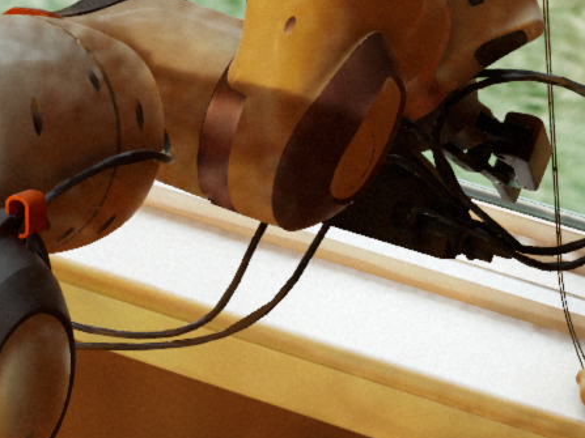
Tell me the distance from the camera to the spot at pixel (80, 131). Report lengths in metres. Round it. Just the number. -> 1.4
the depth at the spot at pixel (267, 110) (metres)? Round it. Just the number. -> 1.6
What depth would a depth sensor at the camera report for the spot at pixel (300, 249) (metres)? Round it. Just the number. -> 2.2
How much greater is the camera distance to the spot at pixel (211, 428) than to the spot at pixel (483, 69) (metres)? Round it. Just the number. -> 0.6
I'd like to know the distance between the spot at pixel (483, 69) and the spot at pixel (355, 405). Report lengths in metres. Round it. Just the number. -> 0.5
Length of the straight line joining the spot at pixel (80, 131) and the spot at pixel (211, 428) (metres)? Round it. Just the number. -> 1.0
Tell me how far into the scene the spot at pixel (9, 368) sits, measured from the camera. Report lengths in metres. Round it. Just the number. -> 1.3
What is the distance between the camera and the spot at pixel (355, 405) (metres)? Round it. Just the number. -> 2.2
